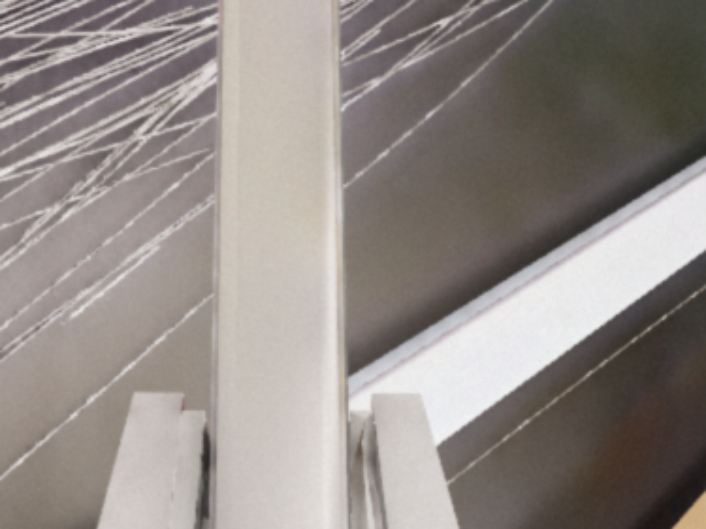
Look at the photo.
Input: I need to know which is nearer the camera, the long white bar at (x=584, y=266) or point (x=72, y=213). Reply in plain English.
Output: Out of the long white bar at (x=584, y=266) and point (x=72, y=213), closest to the camera is point (x=72, y=213).
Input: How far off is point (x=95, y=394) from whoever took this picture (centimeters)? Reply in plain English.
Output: Along the camera's viewing axis, point (x=95, y=394) is 23 centimeters out.
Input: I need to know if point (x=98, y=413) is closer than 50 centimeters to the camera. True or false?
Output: True.
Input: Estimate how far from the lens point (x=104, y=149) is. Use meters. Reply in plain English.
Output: Point (x=104, y=149) has a depth from the camera of 0.24 meters.
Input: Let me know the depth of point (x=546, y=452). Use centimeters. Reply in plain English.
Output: The distance from the camera to point (x=546, y=452) is 32 centimeters.
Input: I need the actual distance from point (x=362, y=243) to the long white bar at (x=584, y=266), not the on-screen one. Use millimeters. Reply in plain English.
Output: The distance of point (x=362, y=243) from the long white bar at (x=584, y=266) is about 77 millimeters.
